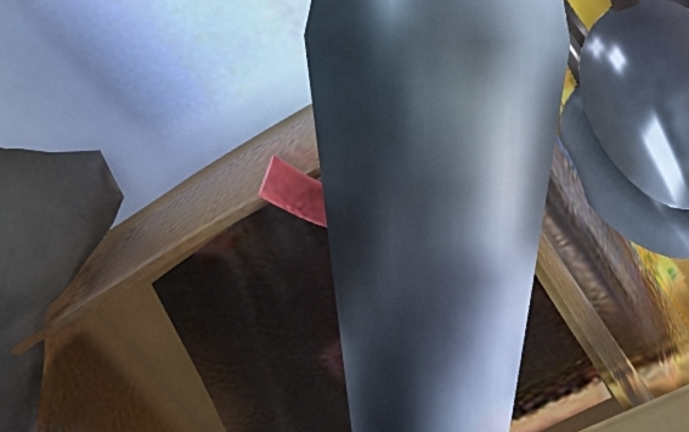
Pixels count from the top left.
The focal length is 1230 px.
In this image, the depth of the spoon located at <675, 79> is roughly 367 millimetres.
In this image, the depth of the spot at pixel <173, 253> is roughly 372 millimetres.
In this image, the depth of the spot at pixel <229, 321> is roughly 398 millimetres.
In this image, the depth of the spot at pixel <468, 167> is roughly 82 millimetres.
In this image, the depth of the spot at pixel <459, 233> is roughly 84 millimetres.
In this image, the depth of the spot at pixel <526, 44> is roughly 77 millimetres.
